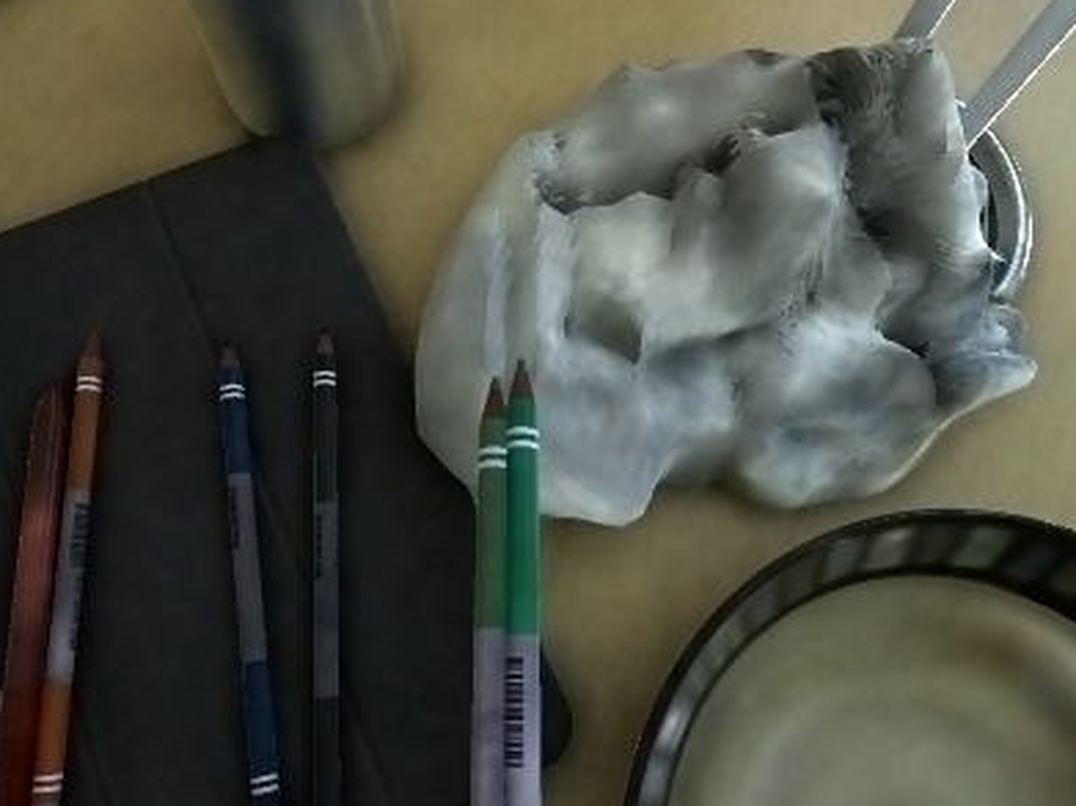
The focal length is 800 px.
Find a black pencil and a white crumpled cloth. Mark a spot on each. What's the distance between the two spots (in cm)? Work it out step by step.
Black pencil: pixel (323, 455), depth ≈ 26.7 cm
White crumpled cloth: pixel (664, 224), depth ≈ 24.4 cm
Offset across the image ≈ 13.1 cm
Depth offset = 26.7 − 24.4 = 2.3 cm
Distance = √(offset across the image² + depth offset²) = √(13.1² + 2.3²) = 13.3 cm
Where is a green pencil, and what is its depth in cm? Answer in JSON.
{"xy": [518, 570], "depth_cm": 16.6}
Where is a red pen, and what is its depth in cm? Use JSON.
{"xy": [15, 746], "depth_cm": 23.5}
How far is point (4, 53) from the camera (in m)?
0.336
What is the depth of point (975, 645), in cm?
25.0
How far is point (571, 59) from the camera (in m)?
0.342
